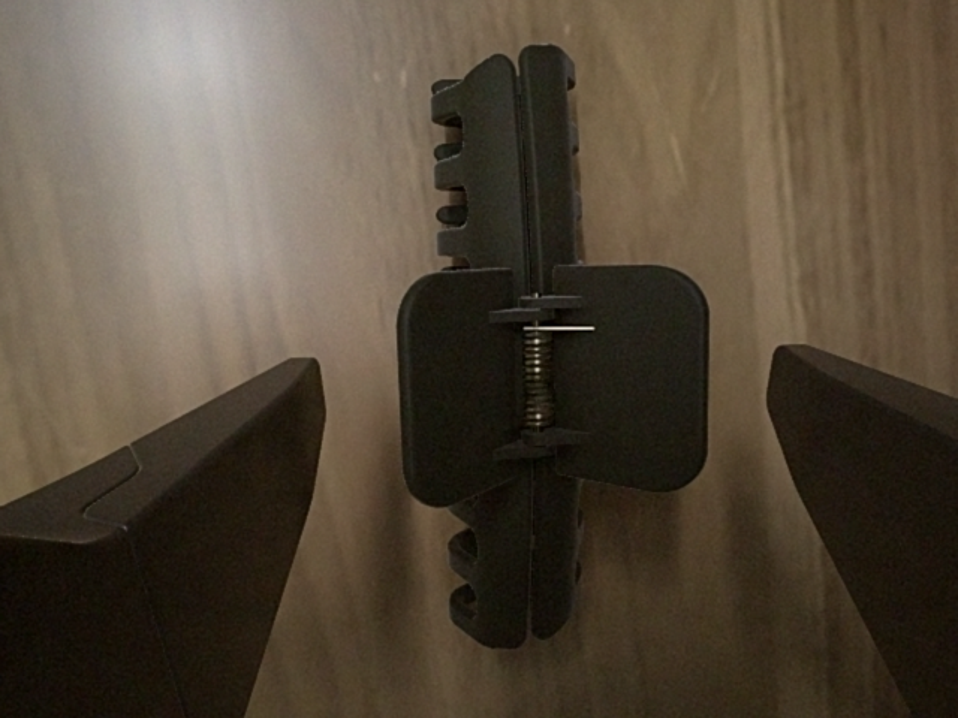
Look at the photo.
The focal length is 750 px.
**Is the spot at pixel (310,196) positioned to the left or right of the gripper in this frame?**
left

**Is the spot at pixel (339,100) positioned to the left or right of the gripper in this frame?**
left

**Is the spot at pixel (696,0) positioned to the left or right of the gripper in this frame?**
right

**What's the end-effector-frame vertical offset between the gripper's line and the spot at pixel (310,196)?**
up 1.6 cm

**Tell me the distance from the camera to the spot at pixel (696,0).**
15.3 cm

